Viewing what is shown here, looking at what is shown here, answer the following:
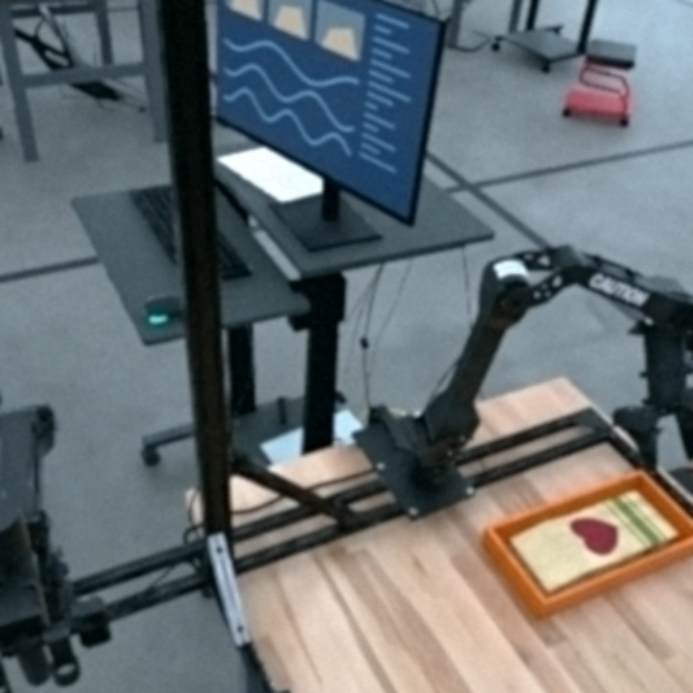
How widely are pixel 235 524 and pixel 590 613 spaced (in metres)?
0.546

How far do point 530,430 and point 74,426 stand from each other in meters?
1.666

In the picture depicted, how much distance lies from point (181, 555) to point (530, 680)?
521mm

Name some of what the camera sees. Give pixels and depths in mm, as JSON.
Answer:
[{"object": "box", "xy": [534, 595], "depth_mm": 1140}]

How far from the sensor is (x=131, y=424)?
2609 mm

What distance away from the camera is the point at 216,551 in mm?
1095

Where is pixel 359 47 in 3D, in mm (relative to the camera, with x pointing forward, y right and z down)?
(1437, 22, -523)

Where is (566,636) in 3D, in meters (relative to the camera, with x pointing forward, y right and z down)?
(1.132, 0.312, 0.410)

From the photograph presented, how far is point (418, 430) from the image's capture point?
127.4 cm

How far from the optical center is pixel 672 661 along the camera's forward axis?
3.644ft

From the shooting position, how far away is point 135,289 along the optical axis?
1645 millimetres

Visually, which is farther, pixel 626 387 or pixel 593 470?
pixel 626 387

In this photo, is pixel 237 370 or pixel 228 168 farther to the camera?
pixel 237 370

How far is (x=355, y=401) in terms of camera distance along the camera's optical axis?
2.764 meters

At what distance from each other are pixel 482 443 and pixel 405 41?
2.261 feet

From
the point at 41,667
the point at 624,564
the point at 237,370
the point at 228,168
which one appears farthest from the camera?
the point at 237,370

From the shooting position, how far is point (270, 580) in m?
1.176

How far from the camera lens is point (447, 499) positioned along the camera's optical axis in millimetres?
1289
